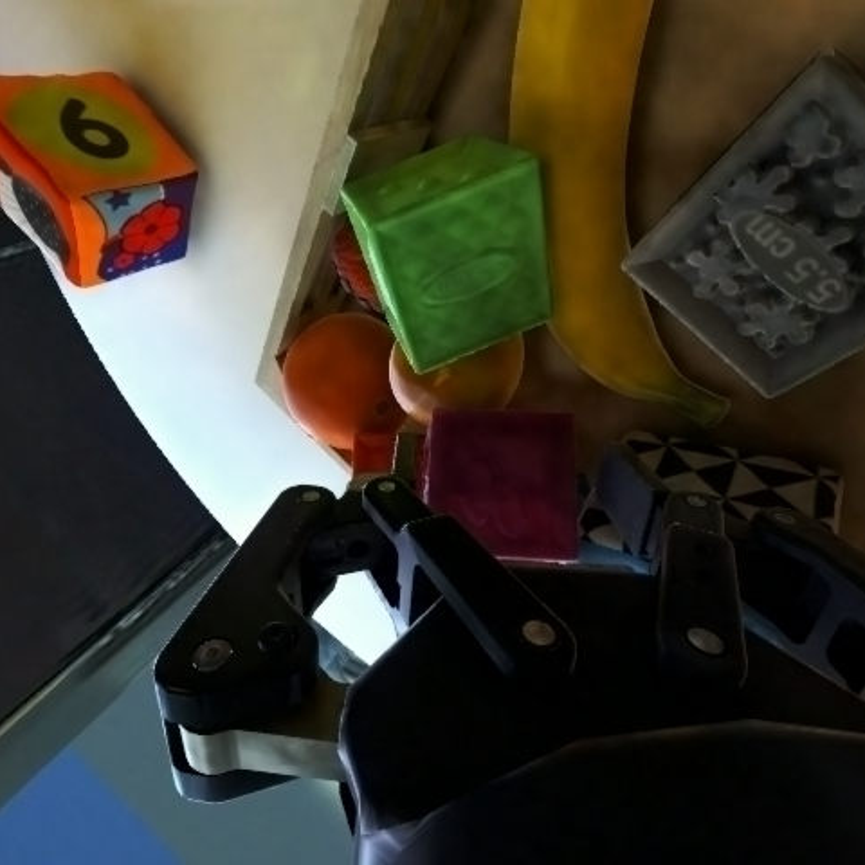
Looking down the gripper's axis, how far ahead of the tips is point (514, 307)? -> Approximately 1.1cm.
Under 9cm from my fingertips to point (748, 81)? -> Nope.
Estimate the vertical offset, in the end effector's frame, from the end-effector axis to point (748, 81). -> Up 11.4cm.
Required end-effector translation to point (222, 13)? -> Left 12.5cm, up 16.9cm, forward 12.4cm.
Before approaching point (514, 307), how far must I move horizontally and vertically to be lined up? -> Right 0.1cm, up 5.1cm.
